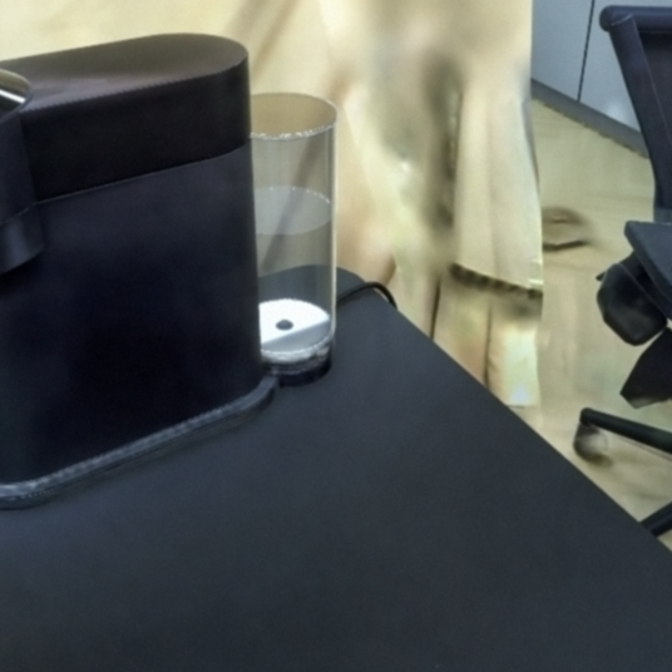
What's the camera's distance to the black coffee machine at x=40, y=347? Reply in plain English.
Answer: Its depth is about 25.3 inches.
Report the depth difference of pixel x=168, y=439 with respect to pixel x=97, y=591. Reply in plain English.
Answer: By about 4.1 inches.
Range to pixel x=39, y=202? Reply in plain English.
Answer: Depth: 23.3 inches.
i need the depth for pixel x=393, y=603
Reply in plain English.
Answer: 24.6 inches, roughly.
